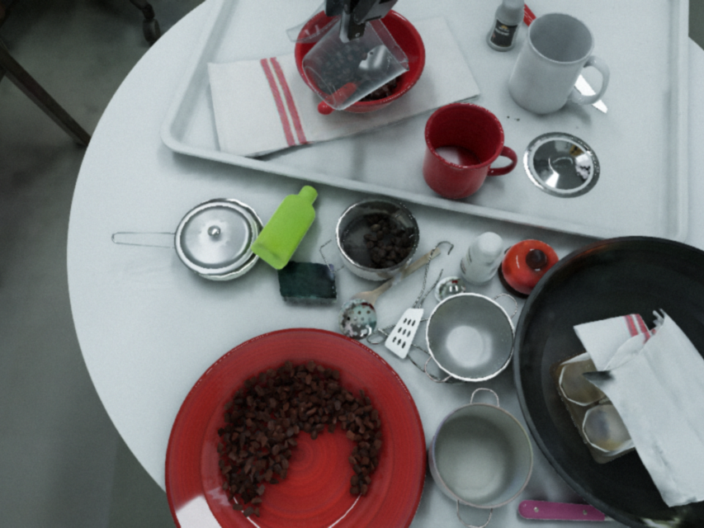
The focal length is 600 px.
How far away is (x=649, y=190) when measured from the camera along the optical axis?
0.752 metres

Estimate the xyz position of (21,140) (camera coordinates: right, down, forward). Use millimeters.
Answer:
(-872, -326, 1625)

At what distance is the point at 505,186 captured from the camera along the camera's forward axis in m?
0.751

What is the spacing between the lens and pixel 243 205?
711 mm

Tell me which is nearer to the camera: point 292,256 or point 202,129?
point 292,256

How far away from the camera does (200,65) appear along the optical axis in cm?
79.1

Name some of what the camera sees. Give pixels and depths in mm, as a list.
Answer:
- white mug [560, 58]: 792 mm
- red plate [309, 489]: 615 mm
- metal container [468, 440]: 637 mm
- white towel [662, 374]: 567 mm
- clear container [354, 66]: 573 mm

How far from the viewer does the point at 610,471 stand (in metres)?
0.622

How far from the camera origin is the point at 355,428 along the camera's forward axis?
0.632 meters

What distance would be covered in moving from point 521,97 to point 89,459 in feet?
3.753

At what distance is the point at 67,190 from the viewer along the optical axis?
1569mm

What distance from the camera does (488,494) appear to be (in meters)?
0.614

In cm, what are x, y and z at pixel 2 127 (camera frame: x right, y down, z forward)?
(-93.2, -36.4, 164.0)

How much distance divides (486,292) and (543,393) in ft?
0.426

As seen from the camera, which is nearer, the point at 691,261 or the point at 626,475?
the point at 626,475

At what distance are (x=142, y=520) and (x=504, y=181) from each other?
103.4 centimetres

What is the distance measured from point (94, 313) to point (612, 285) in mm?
596

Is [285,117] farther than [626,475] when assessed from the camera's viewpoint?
Yes
